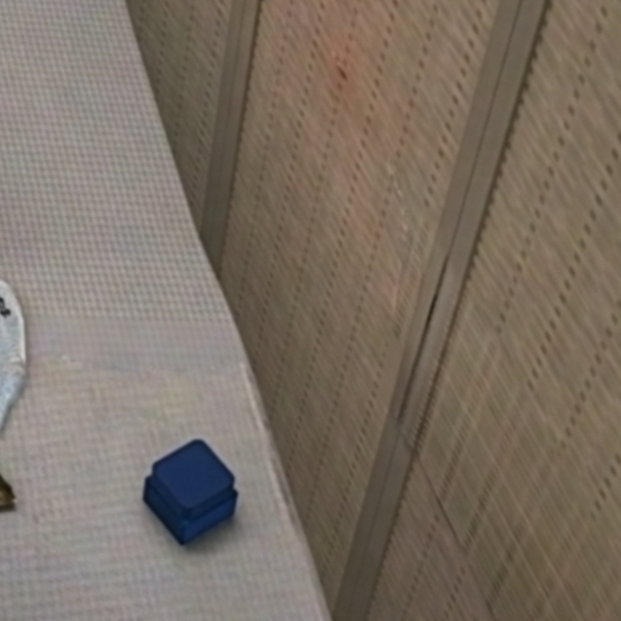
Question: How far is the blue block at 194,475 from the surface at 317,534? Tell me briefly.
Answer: Somewhere around 0.59 metres.

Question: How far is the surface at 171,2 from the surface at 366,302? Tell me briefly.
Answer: Somewhere around 0.54 metres.

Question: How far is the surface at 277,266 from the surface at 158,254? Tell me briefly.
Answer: Somewhere around 0.27 metres.

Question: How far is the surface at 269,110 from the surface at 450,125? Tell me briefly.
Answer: Somewhere around 0.45 metres.

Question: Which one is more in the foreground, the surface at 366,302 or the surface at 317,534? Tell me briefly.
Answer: Should be the surface at 366,302.

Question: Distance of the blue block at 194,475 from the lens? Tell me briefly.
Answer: The depth is 1.70 metres.

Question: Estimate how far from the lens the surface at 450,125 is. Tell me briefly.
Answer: 1.66 metres from the camera.

